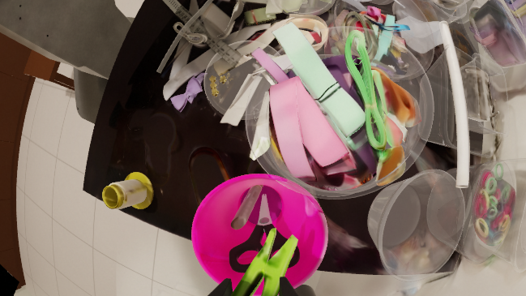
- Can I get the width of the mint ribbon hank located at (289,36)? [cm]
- 2.4 cm
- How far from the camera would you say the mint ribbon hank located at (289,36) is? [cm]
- 19.8 cm
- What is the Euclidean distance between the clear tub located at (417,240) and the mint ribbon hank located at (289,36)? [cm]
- 34.1 cm
